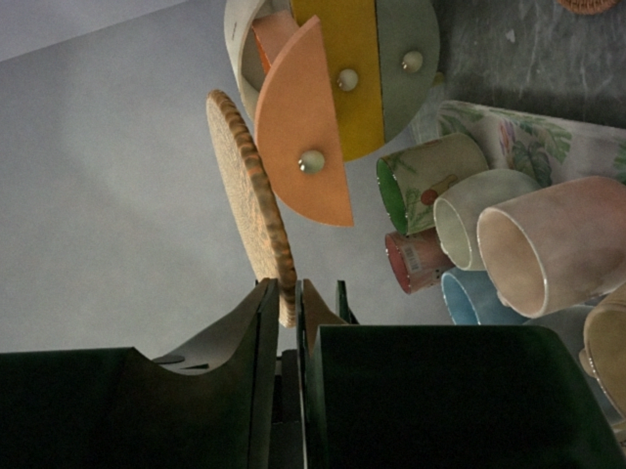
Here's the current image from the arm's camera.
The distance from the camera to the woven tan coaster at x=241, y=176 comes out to fifteen centimetres.
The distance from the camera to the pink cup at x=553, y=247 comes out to twenty-six centimetres.
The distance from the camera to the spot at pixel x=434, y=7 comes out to forty-eight centimetres.
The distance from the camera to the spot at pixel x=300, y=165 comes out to thirty-seven centimetres.
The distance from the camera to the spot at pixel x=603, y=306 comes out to twenty-two centimetres.
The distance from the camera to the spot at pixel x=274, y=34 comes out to thirty-nine centimetres.
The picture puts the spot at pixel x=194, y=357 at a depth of eight centimetres.
